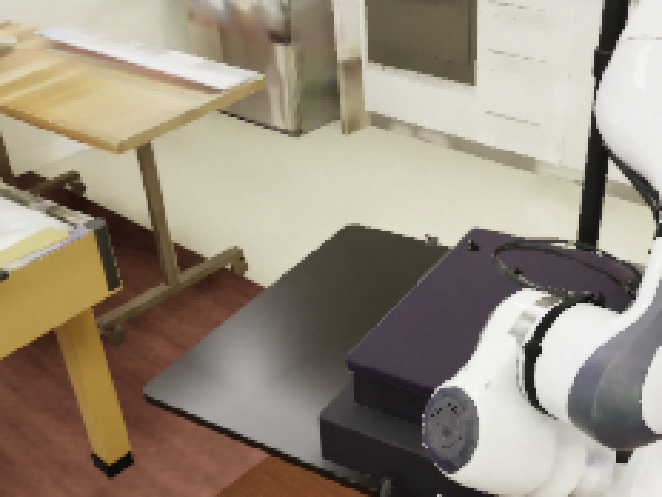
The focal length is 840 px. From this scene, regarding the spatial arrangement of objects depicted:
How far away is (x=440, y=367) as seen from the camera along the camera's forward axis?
97.9 cm

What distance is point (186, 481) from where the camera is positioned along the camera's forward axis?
218.9 cm

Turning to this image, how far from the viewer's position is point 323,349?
1310mm

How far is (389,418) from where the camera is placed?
1039 mm

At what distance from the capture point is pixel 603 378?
59.9cm

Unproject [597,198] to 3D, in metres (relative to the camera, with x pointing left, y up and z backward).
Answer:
(-0.413, 0.073, -1.311)

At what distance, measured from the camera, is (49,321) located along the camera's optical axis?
1.764 m

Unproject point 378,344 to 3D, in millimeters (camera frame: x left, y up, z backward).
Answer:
(-57, -121, -1027)

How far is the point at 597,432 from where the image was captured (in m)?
0.612

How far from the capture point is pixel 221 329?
1379mm

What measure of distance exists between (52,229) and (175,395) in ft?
2.324

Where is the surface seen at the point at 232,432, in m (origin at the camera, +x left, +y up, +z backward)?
(0.139, -0.261, -1.159)

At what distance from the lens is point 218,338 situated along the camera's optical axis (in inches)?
53.45
